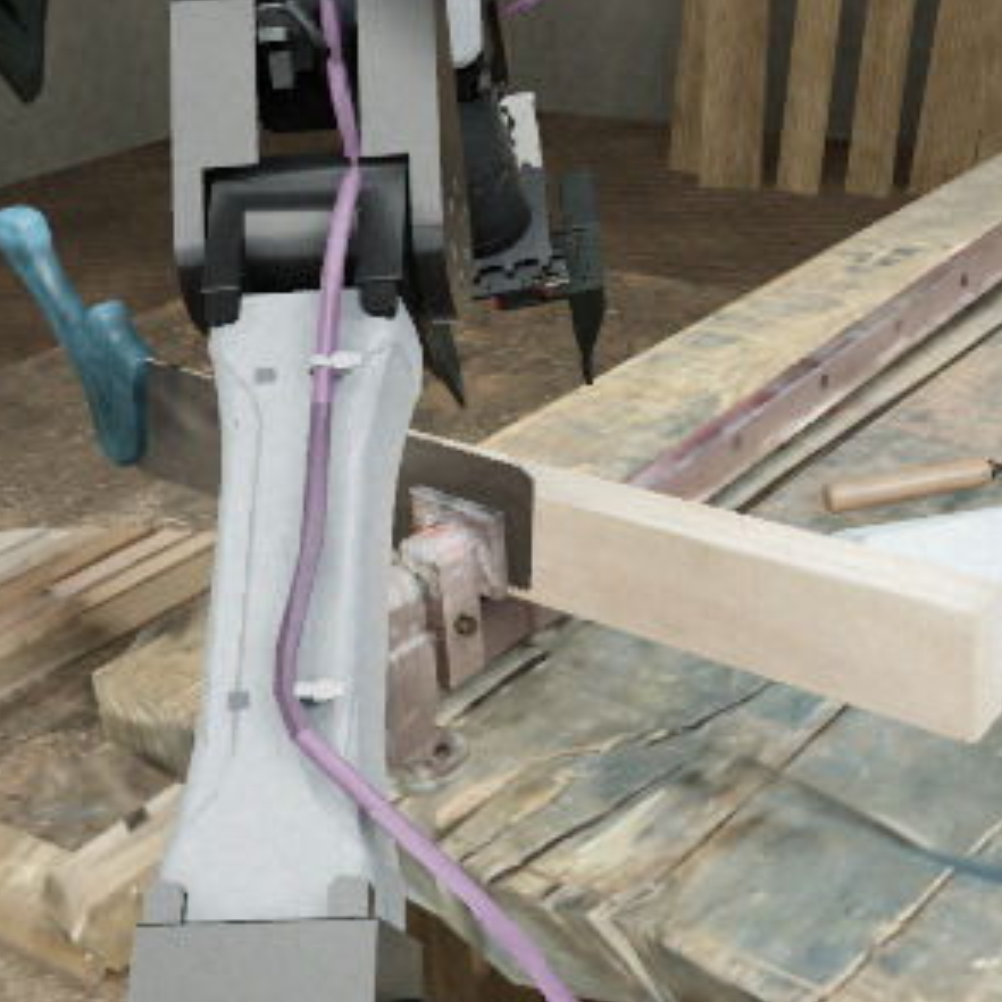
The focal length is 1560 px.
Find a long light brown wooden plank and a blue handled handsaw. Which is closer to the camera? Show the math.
Long light brown wooden plank: at (932, 621), depth ~ 62.3 cm
Blue handled handsaw: at (107, 356), depth ~ 91.4 cm
Comparison: 62.3 < 91.4
Closer: long light brown wooden plank
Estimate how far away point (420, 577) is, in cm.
75.8
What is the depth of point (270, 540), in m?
0.465
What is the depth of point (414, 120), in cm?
51.2
